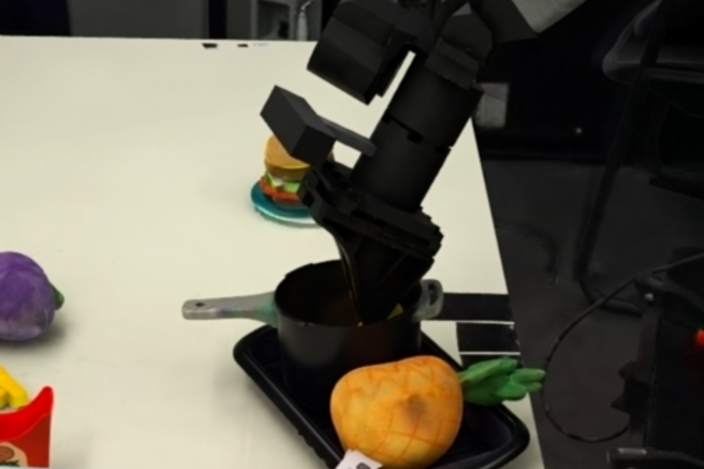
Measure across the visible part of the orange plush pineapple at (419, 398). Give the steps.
True size ≈ 7.3 cm
Opposite edges: (399, 361), (447, 450)
Size in pixels = sqrt((447 - 399)^2 + (450 - 361)^2) = 101 px
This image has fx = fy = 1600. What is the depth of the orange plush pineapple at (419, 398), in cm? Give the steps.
Distance from the camera = focal length * true size / size in pixels = 1600 * 7.3 / 101 = 115.6 cm
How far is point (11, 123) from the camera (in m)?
1.689
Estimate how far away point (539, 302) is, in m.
2.985
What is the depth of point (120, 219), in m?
1.505
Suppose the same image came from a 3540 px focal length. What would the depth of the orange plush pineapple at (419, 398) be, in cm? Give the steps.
Distance from the camera = focal length * true size / size in pixels = 3540 * 7.3 / 101 = 255.9 cm
